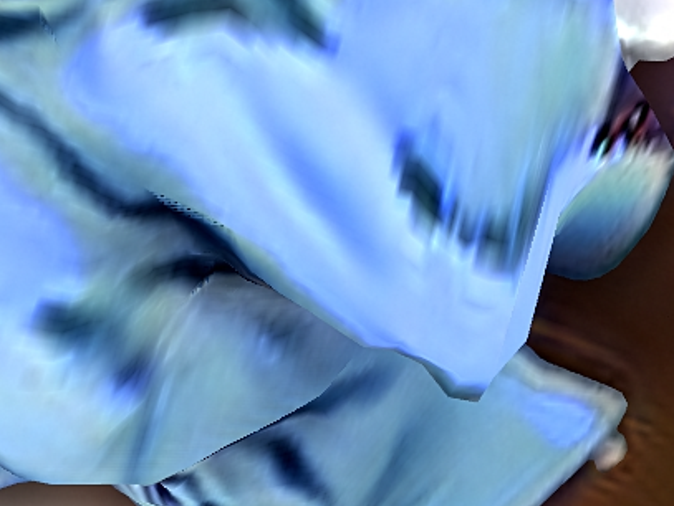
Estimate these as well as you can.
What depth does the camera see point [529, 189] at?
24.8 cm

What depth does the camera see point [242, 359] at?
24.8 cm

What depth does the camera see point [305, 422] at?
27.5 cm

